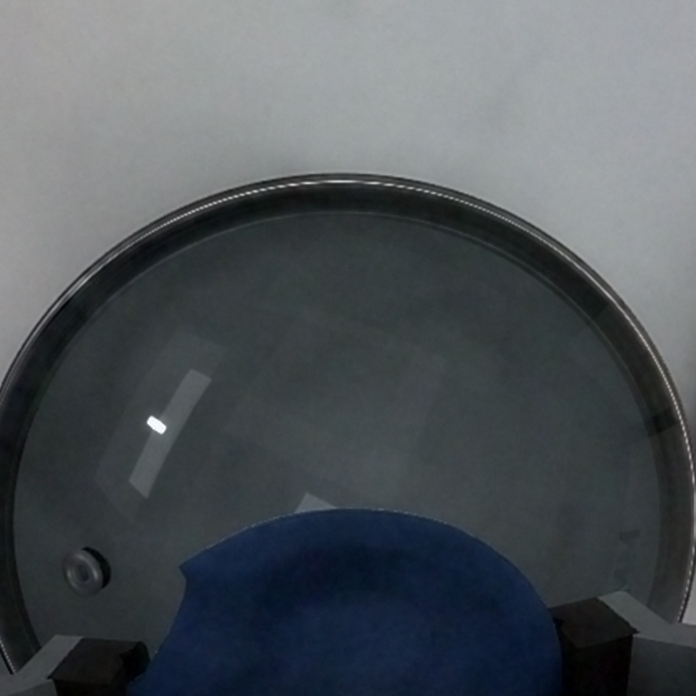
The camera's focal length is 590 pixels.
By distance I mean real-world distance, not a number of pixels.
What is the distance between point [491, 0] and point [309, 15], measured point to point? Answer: roughly 6.8 cm
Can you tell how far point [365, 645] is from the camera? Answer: roughly 7.8 cm
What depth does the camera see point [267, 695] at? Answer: roughly 7.7 cm
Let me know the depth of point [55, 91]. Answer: roughly 17.8 cm
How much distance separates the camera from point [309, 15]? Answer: roughly 18.4 cm
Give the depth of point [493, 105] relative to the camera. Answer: roughly 18.7 cm
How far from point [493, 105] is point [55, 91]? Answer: roughly 15.5 cm
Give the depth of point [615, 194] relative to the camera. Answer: roughly 19.0 cm
